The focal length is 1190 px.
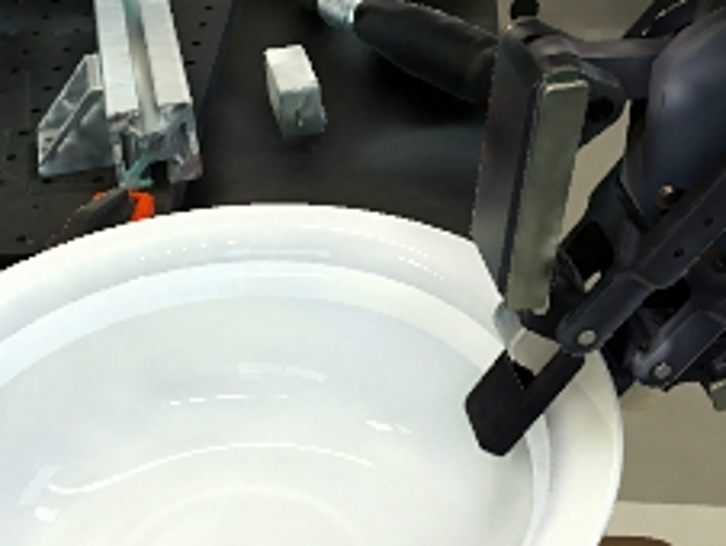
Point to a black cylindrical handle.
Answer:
[454, 69]

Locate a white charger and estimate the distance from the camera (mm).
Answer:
(306,114), 613 mm

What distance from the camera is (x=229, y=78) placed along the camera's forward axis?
2.242 feet

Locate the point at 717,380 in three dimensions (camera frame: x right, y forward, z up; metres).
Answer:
(0.090, 0.313, -0.028)

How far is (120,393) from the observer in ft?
1.272

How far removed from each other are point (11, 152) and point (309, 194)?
0.156 m

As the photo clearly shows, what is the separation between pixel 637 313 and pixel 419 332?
0.073m

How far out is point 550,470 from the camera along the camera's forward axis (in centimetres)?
29.8

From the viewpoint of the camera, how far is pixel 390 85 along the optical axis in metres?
0.665

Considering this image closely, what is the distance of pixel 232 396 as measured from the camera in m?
0.396

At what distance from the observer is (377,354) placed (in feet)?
1.252

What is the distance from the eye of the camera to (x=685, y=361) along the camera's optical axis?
1.012 feet

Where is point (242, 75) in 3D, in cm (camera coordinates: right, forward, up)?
(-6.9, 68.6, 11.1)

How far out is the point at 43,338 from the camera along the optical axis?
1.211 feet

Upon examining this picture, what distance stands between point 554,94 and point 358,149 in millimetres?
354
